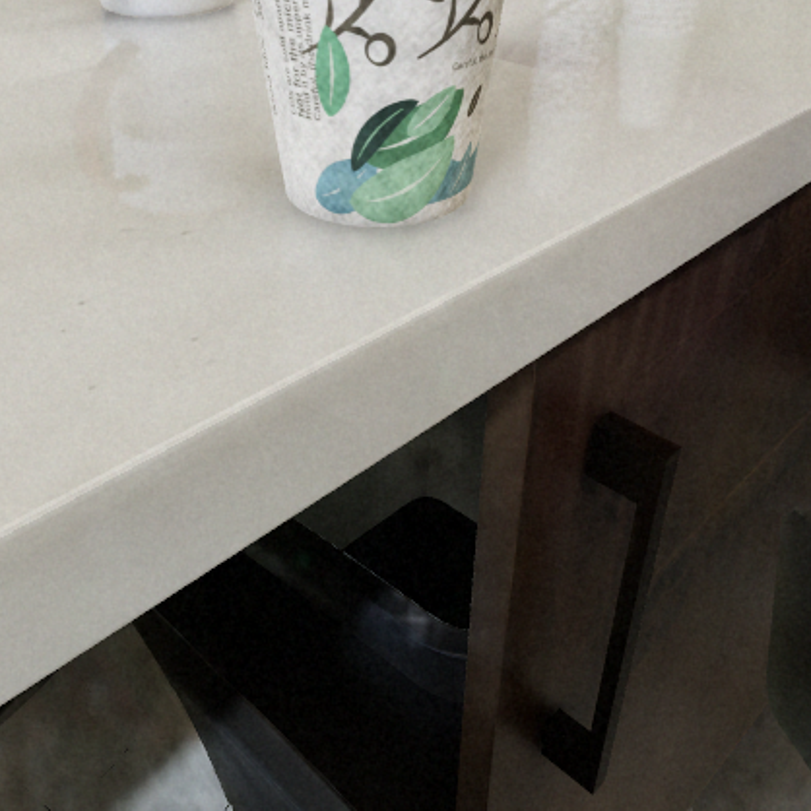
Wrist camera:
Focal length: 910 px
Q1. How far ahead of the fingertips is pixel (237, 311), measured along the gripper's pointing direction?
[A] 5 inches
[B] 9 inches
[C] 1 inch
[D] 3 inches
A1. [A]

Q2. Estimate how much forward motion is left before the fingertips draw even with pixel (282, 326). Use inches.
A2. 5 inches

Q3. What about pixel (61, 474), within 1.7 inches of the jaw tips?
[A] Yes
[B] No
A3. [B]

Q4. What would it take, sideways and vertically, for the arm to point at pixel (282, 326)?
[A] 1 inch right / 0 inches up
[B] 1 inch left / 0 inches up
A4. [B]

Q5. On which side, left or right, of the fingers is pixel (237, 311)?
[A] left
[B] right
A5. [A]

